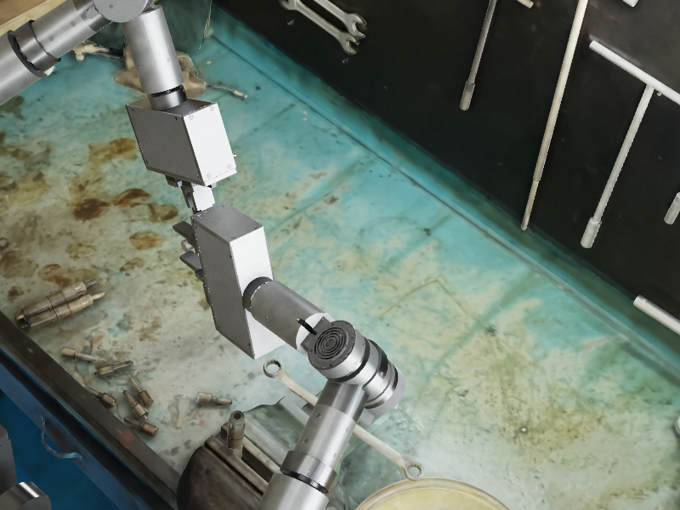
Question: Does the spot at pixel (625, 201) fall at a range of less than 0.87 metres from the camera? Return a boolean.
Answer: false

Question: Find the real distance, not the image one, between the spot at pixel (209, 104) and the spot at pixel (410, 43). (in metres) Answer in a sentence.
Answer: In the real scene, the spot at pixel (209, 104) and the spot at pixel (410, 43) are separated by 0.42 metres, point to point.

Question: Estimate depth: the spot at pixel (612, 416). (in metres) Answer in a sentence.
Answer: From the viewpoint of this photo, the spot at pixel (612, 416) is 1.58 metres away.

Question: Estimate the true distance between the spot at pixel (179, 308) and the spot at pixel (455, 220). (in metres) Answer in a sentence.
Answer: The direct distance between the spot at pixel (179, 308) and the spot at pixel (455, 220) works out to 0.42 metres.

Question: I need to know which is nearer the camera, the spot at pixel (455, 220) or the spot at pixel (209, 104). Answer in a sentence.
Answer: Comparing the spot at pixel (455, 220) with the spot at pixel (209, 104), the nearer to the camera is the spot at pixel (209, 104).

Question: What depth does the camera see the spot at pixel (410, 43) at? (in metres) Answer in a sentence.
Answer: The estimated depth of the spot at pixel (410, 43) from the camera is 1.66 metres.

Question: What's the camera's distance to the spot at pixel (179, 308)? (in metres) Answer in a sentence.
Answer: The camera is separated from the spot at pixel (179, 308) by 1.62 metres.

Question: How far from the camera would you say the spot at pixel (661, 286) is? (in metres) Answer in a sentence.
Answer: As far as I can tell, the spot at pixel (661, 286) is 1.59 metres from the camera.

